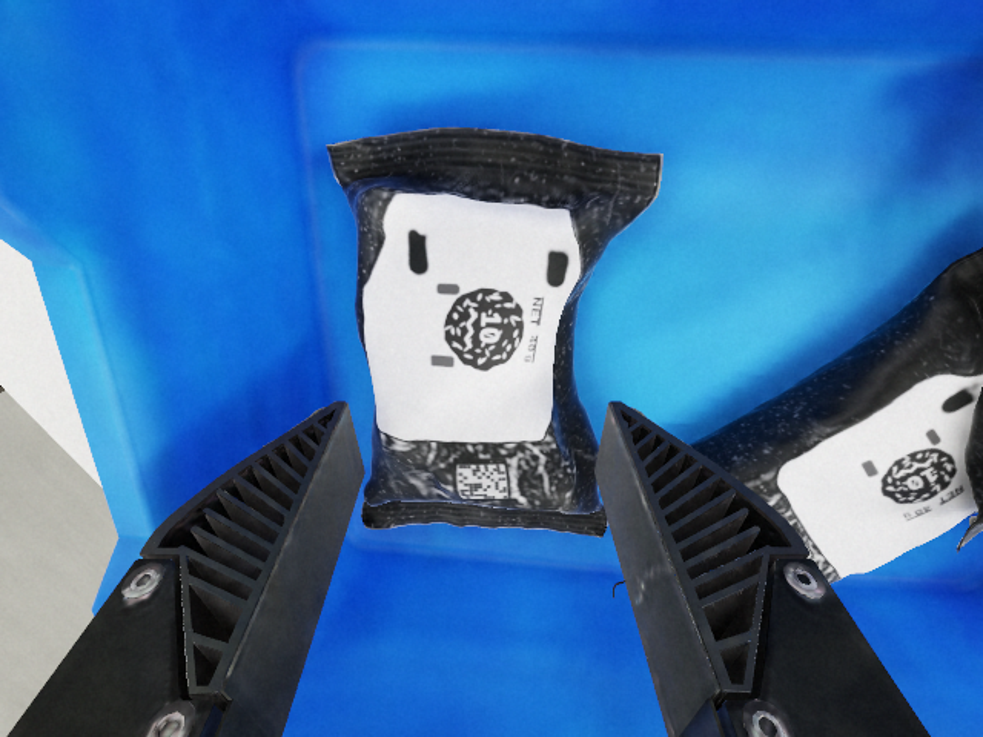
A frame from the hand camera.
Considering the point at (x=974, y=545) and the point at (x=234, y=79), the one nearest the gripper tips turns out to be the point at (x=234, y=79).
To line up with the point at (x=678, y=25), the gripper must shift right.
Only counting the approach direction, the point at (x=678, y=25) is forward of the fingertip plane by 5.5 centimeters.
